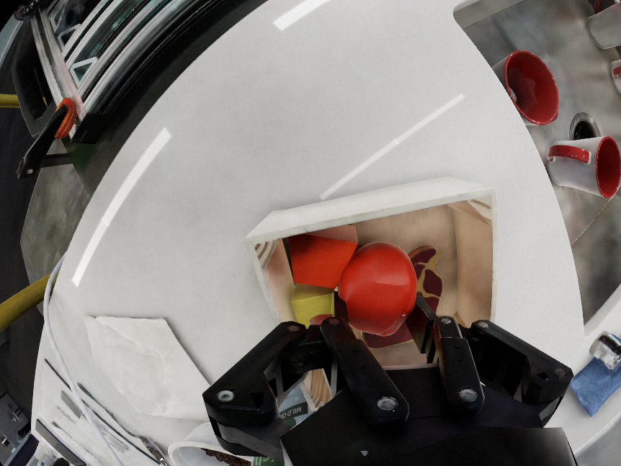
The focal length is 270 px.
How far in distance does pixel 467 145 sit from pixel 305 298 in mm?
159

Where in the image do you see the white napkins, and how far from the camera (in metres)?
(145, 381), 0.249 metres

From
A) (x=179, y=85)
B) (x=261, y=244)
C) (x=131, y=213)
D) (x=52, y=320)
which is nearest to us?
(x=261, y=244)

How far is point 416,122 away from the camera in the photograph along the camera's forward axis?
167mm

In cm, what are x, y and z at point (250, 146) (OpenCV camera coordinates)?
(-4.2, -6.0, 18.0)

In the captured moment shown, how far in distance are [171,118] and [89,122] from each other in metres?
0.113

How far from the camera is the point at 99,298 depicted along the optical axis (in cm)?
22.9

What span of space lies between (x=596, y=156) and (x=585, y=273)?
196mm

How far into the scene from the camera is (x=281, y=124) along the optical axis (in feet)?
0.573

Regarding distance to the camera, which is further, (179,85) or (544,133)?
(544,133)

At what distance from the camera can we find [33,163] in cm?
17.6

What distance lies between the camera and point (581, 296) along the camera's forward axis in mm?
251

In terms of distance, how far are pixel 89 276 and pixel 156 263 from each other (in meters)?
0.108

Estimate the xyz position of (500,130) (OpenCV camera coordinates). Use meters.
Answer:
(0.143, -0.081, 0.160)

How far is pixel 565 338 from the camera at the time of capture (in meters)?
0.203

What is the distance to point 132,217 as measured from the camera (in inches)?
7.90

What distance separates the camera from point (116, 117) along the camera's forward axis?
0.217 meters

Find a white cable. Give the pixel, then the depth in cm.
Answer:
(50, 331), 21.9 cm

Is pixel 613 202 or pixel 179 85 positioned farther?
pixel 613 202

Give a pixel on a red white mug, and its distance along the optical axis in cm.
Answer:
(573,163), 24.6 cm
